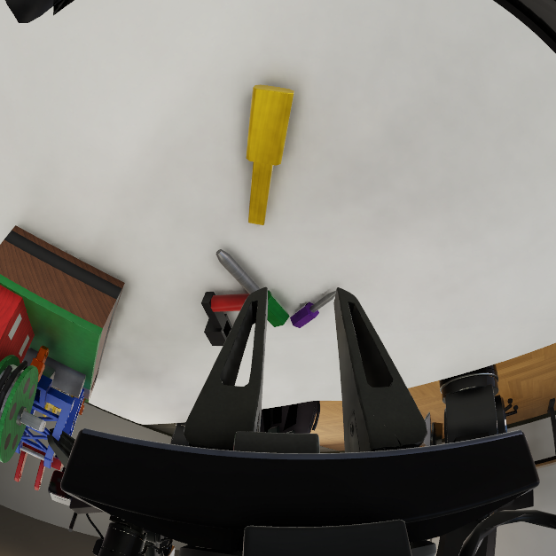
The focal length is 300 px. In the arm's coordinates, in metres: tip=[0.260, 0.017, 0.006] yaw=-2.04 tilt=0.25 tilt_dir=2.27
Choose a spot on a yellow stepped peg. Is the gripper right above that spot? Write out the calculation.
Yellow stepped peg: pixel (268, 144)
Where the gripper would land: (308, 221)
Error right in the picture ≈ -0.019 m
Error up in the picture ≈ 0.047 m
Picture right, in the arm's axes = (cos(yaw), sin(yaw)) = (cos(-2.04), sin(-2.04)) = (-0.452, -0.892)
Picture up, in the arm's axes = (-sin(yaw), cos(yaw)) = (0.892, -0.452)
Move = error right × picture right + error up × picture up = -0.019 × (-0.452, -0.892) + 0.047 × (0.892, -0.452) = (0.051, -0.004) m
Goal = tip + move = (0.260, 0.017) + (0.051, -0.004) = (0.311, 0.013) m
Length of the move = √(0.051² + (-0.004)²) = 0.051 m
Lined up (within 0.02 m)? 0.051 ≥ 0.02, so no
